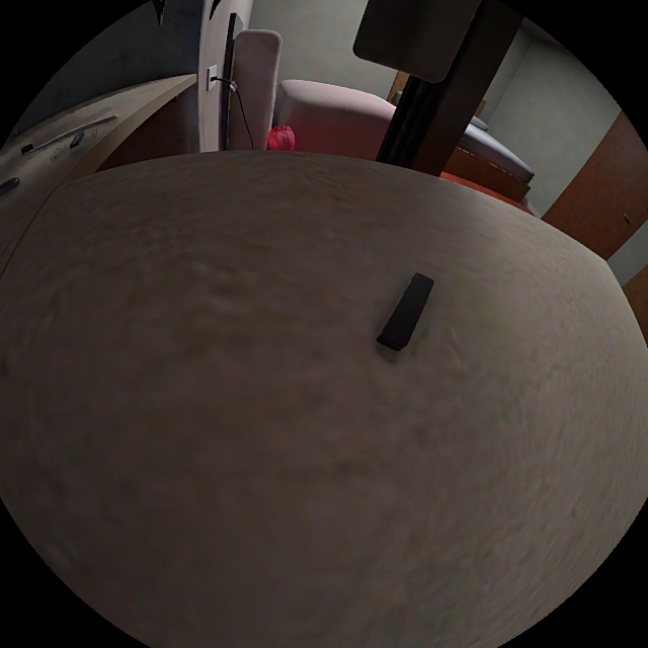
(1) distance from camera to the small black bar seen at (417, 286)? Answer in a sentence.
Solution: Relative to the camera, the small black bar seen at (417, 286) sits at a depth of 3.8 in.
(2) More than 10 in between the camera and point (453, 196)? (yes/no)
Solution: No
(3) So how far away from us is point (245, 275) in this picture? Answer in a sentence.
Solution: Along the camera's viewing axis, point (245, 275) is 3.4 in out.
